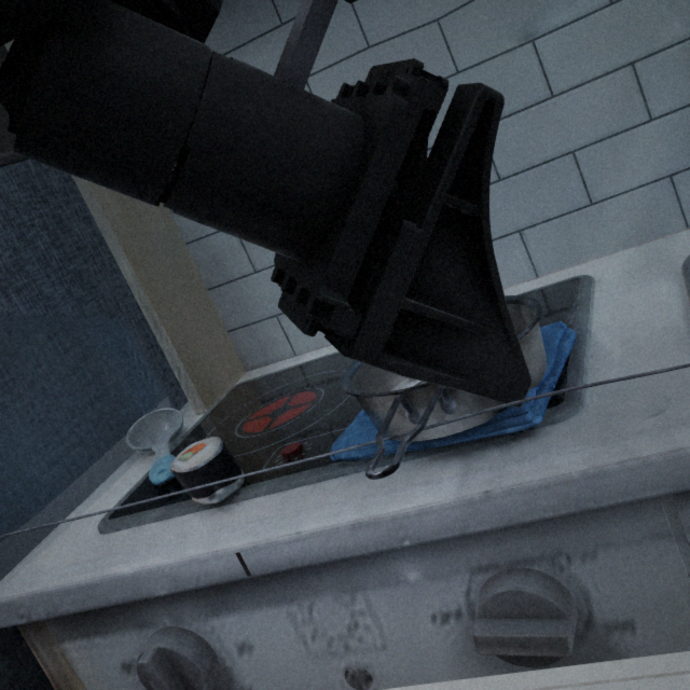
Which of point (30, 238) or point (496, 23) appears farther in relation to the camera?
point (30, 238)

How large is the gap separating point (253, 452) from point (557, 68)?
302 mm

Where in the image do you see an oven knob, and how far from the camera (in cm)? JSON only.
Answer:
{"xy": [514, 601], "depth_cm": 33.7}

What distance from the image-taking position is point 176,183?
0.268 m

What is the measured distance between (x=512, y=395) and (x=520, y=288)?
257 mm

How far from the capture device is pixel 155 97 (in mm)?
254

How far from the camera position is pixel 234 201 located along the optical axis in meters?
0.273

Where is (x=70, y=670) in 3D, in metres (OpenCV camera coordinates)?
(-0.151, 0.178, 0.456)

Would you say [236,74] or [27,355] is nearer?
[236,74]

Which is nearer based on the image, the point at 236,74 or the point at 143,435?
the point at 236,74

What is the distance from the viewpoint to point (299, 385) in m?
0.558

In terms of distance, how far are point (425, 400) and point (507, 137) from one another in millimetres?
260

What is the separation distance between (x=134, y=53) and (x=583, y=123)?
13.92 inches

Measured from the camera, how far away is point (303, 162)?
0.271 m

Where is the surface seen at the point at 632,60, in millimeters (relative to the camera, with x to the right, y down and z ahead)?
(175, -173, 506)

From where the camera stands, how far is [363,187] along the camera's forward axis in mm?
270

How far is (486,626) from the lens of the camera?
34.0 centimetres

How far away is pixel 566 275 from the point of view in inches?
21.72
